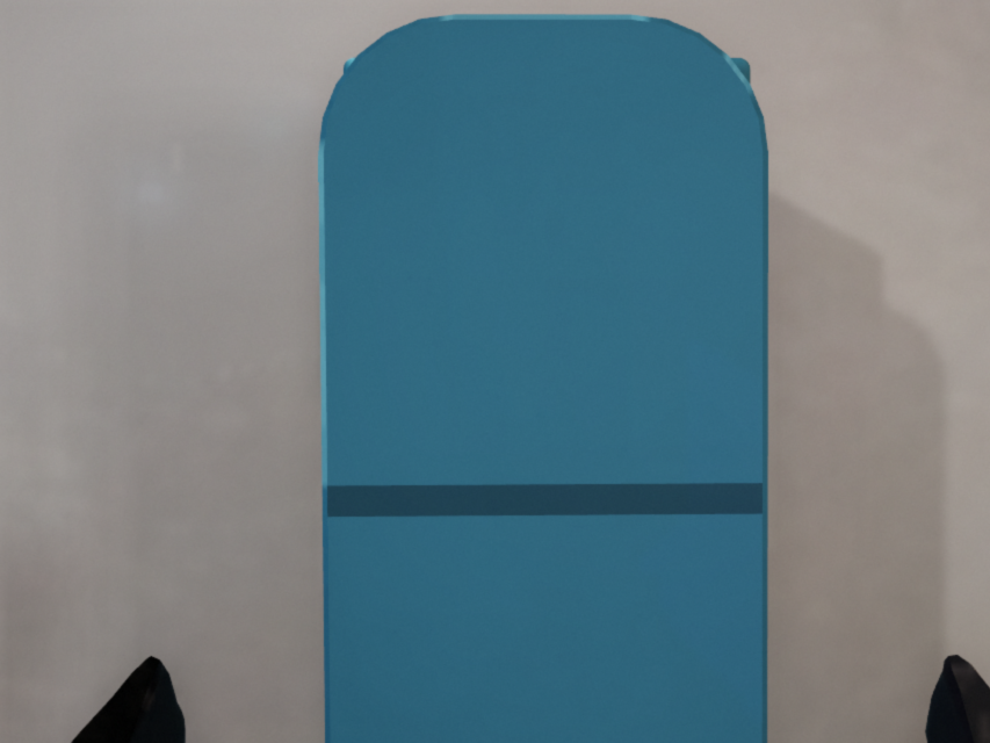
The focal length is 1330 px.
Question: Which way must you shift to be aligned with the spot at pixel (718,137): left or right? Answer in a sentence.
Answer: Compared with the jaws, the spot at pixel (718,137) is off to the right.

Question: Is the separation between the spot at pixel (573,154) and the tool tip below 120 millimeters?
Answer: Yes

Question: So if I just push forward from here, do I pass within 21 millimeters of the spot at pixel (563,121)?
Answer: No

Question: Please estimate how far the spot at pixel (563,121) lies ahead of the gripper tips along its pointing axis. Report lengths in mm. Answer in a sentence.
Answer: In the pointing direction, the distance still to close between the jaws and the spot at pixel (563,121) is 8 millimeters.

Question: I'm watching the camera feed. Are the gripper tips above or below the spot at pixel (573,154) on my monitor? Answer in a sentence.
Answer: In the picture, the gripper tips are below the spot at pixel (573,154).

